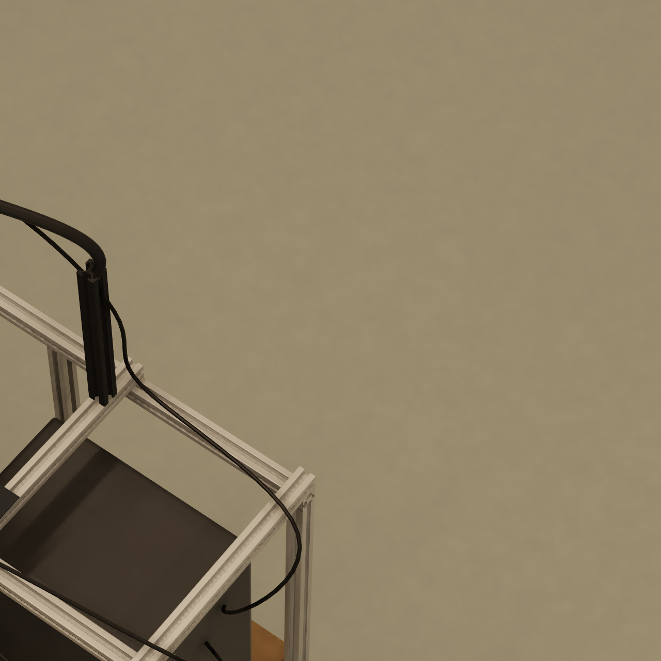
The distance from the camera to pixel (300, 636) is 2.67 m.
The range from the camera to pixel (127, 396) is 2.52 m.
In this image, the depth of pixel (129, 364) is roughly 2.50 m.
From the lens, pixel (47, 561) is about 2.46 m away.
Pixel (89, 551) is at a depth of 2.47 m.
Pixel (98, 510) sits 2.49 m from the camera.
